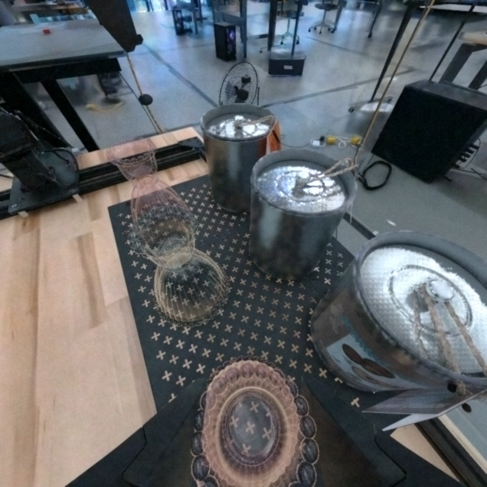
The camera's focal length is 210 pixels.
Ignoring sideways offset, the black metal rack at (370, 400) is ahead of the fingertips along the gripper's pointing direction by 6 centimetres.
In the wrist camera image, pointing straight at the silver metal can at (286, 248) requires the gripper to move up.
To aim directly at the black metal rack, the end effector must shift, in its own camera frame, down.
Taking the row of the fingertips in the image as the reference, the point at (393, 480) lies below it.
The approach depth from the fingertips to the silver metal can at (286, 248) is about 7 centimetres.
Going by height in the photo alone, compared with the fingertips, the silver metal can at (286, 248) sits higher.
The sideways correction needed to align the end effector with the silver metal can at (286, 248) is 3 centimetres to the right.
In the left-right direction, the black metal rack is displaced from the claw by 9 centimetres to the right.
